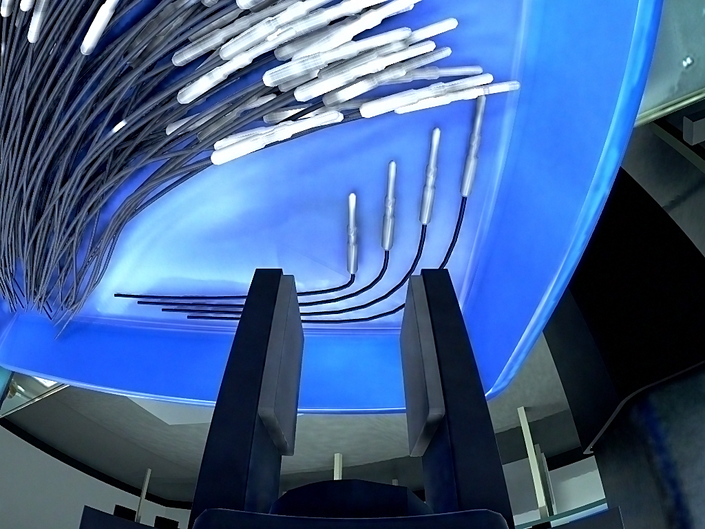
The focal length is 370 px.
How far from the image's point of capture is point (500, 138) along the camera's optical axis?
0.408 ft

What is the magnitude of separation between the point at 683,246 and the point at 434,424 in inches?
14.52

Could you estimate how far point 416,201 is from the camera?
14.5 cm

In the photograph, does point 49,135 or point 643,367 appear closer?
point 49,135

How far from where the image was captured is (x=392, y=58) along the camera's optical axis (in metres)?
0.088

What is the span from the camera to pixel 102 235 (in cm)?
14.1

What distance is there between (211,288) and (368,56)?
5.45 inches

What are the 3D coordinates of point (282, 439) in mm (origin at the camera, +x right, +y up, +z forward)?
(-15, -37, 70)

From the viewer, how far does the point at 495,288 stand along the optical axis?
15.6cm

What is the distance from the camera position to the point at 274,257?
165 millimetres

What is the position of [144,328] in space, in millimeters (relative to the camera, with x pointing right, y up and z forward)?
(-130, -40, 201)

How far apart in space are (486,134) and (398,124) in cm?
3.3

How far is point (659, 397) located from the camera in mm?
191

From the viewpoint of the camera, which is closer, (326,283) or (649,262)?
(326,283)

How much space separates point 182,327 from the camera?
0.660 feet

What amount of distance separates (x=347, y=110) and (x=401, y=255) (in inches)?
2.80

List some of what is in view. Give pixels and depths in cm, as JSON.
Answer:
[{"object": "silver connector", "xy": [478, 120], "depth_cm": 11.7}]

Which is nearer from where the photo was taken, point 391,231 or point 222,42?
point 222,42
